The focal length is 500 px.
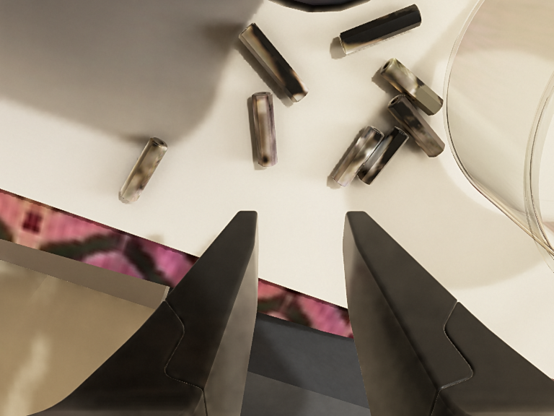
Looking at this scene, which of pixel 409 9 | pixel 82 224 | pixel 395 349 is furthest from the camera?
pixel 82 224

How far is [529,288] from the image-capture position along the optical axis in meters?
0.19

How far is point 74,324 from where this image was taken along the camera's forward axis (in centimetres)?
93.0

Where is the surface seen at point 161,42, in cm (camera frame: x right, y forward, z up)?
(-3.5, 15.1, 5.0)

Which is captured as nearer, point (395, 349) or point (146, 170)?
point (395, 349)

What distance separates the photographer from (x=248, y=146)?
0.17 m

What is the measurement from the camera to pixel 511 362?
0.06 meters

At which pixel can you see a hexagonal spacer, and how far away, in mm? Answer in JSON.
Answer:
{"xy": [265, 106], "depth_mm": 153}

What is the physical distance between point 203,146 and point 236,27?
39 mm

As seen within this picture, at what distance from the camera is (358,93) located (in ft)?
0.52

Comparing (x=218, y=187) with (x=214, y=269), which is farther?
(x=218, y=187)

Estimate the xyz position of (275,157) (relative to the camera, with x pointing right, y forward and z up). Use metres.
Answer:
(0.000, 0.162, 0.016)

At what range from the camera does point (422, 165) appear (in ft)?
0.55

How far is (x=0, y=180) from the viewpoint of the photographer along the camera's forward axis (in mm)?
171

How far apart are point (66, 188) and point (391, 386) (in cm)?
13.5

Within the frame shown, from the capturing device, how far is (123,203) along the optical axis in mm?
174

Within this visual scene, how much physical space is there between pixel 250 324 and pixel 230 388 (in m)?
0.02

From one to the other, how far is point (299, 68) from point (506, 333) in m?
0.13
